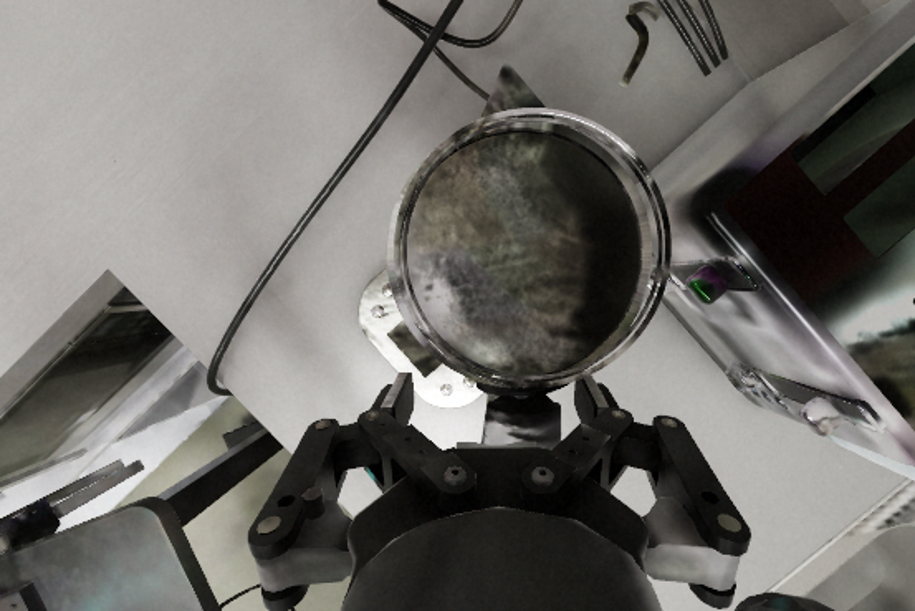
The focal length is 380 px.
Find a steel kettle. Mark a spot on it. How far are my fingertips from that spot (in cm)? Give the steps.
Where the fingertips would meet: pixel (494, 376), depth ~ 21.2 cm
Steel kettle: pixel (520, 224), depth ~ 15.3 cm
Forward = object depth - fingertip depth = 15.3 - 21.2 = -5.9 cm
Right of the fingertips ~ 1.0 cm
Down from the fingertips ~ -7.1 cm
Distance = sqrt(forward**2 + right**2 + down**2) = sqrt((-5.9)**2 + 1.0**2 + (-7.1)**2) = 9.3 cm
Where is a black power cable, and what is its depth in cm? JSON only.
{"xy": [220, 353], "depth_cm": 38.0}
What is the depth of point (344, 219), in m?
0.41
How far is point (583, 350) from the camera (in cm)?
16.2
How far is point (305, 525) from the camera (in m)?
0.11
